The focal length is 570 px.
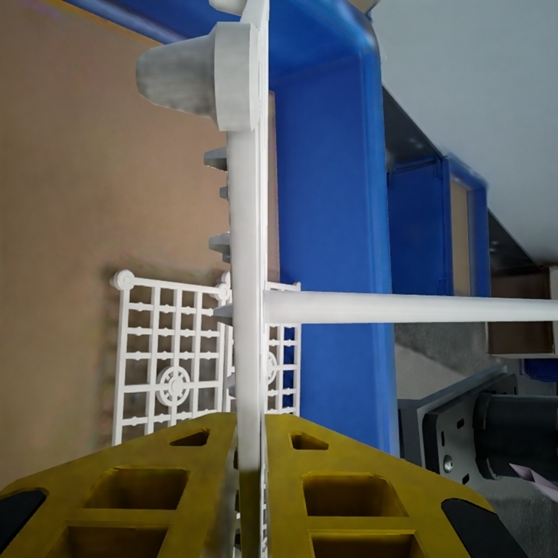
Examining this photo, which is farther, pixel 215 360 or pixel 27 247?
pixel 215 360

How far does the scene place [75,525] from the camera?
61 millimetres

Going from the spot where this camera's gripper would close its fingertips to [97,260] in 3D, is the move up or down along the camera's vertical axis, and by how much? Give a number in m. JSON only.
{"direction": "up", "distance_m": 0.034}

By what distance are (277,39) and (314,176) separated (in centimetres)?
7.6

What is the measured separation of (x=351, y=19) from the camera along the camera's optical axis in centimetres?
30.1

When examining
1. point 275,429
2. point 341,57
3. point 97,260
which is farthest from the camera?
point 341,57

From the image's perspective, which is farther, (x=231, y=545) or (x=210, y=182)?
(x=210, y=182)

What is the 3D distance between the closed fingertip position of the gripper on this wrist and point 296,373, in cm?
23.0

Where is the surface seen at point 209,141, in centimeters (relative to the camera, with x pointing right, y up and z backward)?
(-3.5, 7.0, -29.2)

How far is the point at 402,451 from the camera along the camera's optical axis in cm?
48.1

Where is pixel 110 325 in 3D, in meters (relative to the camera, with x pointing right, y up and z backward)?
(-0.071, -0.020, -0.240)

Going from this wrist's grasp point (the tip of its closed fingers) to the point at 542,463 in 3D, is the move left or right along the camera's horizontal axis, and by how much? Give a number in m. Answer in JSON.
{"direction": "right", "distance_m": 0.193}

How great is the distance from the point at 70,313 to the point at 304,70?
0.648 feet

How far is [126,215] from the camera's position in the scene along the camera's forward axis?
249 mm

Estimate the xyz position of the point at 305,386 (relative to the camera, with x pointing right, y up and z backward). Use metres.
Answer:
(0.015, -0.061, -0.326)

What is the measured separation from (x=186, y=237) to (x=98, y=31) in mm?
97

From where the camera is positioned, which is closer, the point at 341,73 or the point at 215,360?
the point at 215,360

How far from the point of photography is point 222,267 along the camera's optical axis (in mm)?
295

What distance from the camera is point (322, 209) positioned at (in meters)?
0.32

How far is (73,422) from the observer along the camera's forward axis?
225 mm

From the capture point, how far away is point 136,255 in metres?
0.25

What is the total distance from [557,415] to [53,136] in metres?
0.38

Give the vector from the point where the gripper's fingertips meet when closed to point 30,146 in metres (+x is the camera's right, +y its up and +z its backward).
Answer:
(-0.089, 0.077, -0.120)

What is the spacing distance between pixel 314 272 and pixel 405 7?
4.746ft

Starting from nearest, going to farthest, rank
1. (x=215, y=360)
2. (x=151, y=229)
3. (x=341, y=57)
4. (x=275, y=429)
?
1. (x=275, y=429)
2. (x=151, y=229)
3. (x=215, y=360)
4. (x=341, y=57)

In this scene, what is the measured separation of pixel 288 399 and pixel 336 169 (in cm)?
13.5

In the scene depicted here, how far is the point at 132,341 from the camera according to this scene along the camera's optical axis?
0.25 metres
